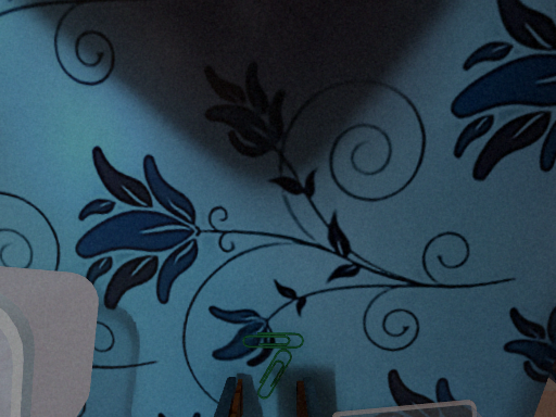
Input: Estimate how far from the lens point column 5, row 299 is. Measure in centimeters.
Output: 8.1 cm
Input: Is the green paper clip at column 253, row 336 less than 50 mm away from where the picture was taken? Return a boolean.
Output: false
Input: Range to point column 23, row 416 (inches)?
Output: 3.3 in
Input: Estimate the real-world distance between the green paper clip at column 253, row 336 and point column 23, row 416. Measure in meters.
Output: 0.081 m
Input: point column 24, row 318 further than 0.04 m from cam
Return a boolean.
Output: true
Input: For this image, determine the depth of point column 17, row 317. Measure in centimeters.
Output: 8.0 cm
